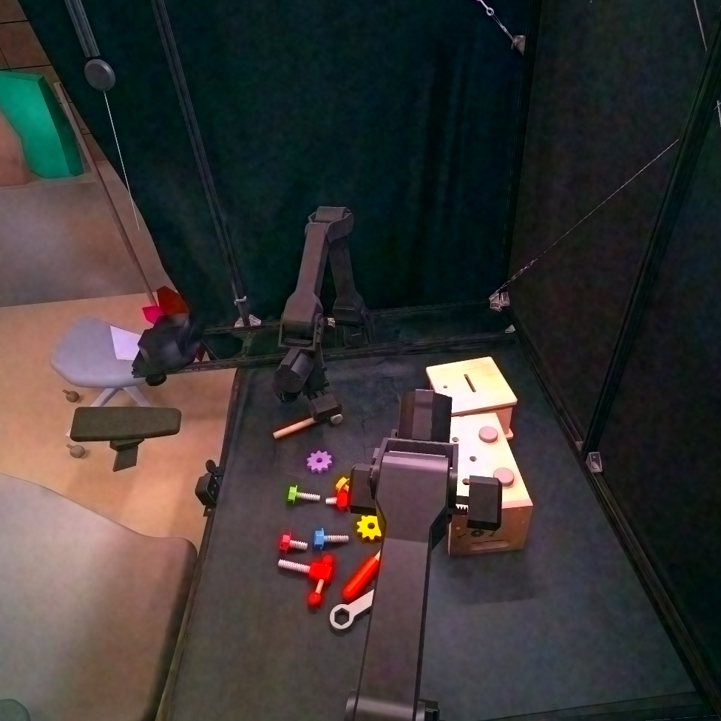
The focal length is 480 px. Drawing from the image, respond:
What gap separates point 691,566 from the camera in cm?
66.7

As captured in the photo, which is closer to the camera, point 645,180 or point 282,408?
point 645,180

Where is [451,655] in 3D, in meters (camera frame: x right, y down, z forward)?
(0.134, 0.435, 0.702)

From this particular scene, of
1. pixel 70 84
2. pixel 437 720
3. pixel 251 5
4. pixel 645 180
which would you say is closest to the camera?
pixel 437 720

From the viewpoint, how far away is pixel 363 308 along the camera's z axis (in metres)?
1.210

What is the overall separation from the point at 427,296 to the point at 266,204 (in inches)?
20.31

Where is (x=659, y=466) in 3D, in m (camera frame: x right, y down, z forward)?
(0.453, 0.161, 0.724)

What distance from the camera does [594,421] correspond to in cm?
86.9

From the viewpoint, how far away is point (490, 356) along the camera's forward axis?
1.238 meters

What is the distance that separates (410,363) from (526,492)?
539mm

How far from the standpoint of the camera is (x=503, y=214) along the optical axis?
1266 mm

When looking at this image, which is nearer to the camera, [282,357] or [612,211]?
[612,211]

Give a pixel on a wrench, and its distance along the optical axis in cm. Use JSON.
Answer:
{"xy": [361, 605], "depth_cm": 76.0}

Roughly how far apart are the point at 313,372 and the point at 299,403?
0.202 metres

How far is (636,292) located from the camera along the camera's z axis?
2.304 ft

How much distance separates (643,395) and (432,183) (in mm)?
723

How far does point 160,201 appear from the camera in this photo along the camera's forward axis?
129.6 cm

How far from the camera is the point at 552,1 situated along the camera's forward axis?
935mm
